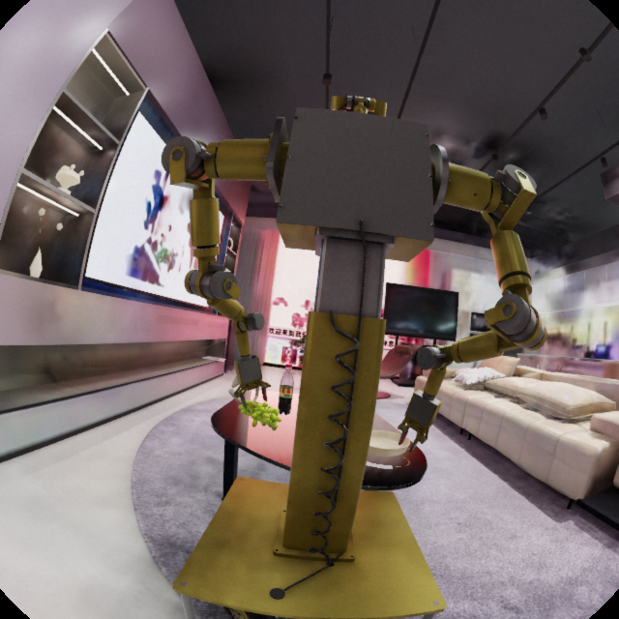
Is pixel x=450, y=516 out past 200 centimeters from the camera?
No
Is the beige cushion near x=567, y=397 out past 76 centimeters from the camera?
Yes
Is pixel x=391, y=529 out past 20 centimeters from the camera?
Yes
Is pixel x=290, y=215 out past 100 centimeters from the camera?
No
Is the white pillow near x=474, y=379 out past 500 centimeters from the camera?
No
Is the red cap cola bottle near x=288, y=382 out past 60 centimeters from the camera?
Yes
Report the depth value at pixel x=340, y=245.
It's 51.8 centimeters away.
